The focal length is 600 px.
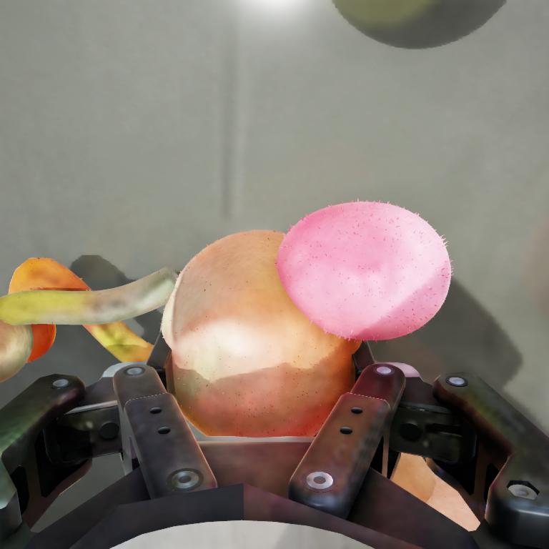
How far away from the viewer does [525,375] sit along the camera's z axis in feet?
0.916

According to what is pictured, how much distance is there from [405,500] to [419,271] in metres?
0.060

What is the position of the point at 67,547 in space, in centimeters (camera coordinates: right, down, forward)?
(-3.6, 4.8, 10.5)

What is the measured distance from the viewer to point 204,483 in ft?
0.364

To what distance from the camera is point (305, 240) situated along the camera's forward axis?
0.163 meters

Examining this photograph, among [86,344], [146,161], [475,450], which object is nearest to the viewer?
[475,450]

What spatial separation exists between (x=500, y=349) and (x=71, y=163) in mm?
209

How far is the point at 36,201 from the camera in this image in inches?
10.31

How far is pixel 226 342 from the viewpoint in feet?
0.544

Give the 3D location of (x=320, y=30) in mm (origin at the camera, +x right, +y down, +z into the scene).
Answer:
(18, -97, 237)

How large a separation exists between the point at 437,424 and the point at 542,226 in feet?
0.455

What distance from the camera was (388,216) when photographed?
0.160m

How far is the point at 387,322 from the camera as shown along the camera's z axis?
158 millimetres

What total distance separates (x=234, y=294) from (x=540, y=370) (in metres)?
0.178

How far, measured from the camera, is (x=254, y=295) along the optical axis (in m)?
0.167

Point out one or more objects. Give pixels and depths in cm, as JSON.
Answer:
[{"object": "orange knobbly toy", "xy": [226, 317], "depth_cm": 16.7}]

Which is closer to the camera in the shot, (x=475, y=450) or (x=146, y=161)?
(x=475, y=450)

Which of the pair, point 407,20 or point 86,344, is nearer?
point 407,20
